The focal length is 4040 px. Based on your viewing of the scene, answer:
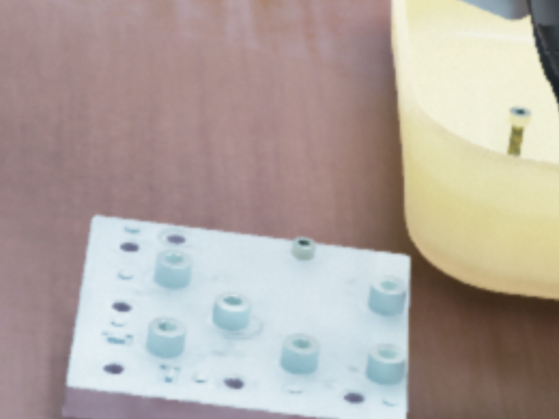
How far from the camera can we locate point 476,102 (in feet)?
5.150

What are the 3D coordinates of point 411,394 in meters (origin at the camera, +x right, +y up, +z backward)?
(0.045, -0.063, -1.378)

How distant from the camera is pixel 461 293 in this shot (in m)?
1.443

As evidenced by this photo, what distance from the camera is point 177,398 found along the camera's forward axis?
1290 millimetres

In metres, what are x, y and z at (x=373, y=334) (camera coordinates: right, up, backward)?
(0.031, -0.041, -1.340)

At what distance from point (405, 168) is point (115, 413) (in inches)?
8.41

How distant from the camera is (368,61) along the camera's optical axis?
1.593 m

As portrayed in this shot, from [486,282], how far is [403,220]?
6.2 cm

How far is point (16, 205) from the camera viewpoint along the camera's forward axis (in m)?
1.457

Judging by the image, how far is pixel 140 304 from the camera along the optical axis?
52.68 inches

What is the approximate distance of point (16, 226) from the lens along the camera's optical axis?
4.736 feet

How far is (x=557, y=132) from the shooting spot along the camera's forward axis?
1557 mm

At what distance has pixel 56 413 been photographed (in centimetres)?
133.9

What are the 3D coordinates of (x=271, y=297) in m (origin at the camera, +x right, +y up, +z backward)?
(-0.003, -0.030, -1.352)
